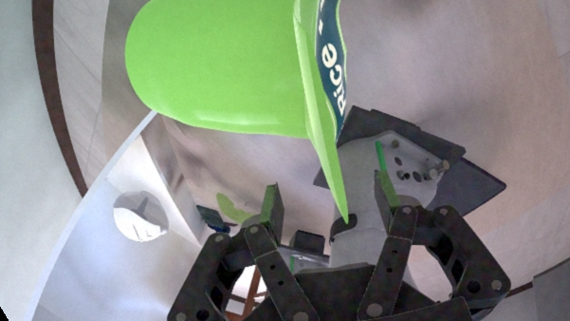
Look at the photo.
Query: Should the TCP slide left or right to align with point <361, 252>?
Options: right | left
Result: right
Query: Sideways and up-down adjustment to point the claw at point <170, 37>?
Options: 193 millimeters to the right, 103 millimeters up | 193 millimeters to the left, 103 millimeters up | 193 millimeters to the right, 103 millimeters down | 193 millimeters to the left, 103 millimeters down
Result: 193 millimeters to the left, 103 millimeters up
Query: In which lateral direction, left or right, does point <349, 232> sit relative to the gripper?
Options: right | left
Result: right
Query: In this wrist-cam shot, should you move up or down to point straight at point <349, 232>?
Options: up | down
Result: down
Query: How much more must the gripper move forward for its fingers to be level with point <361, 252>?
Options: 28 millimeters | 47 millimeters | 17 millimeters
Result: 47 millimeters
Query: How far to go forward till I'm level with point <349, 232>?
Options: 81 millimeters | 56 millimeters
Result: 81 millimeters
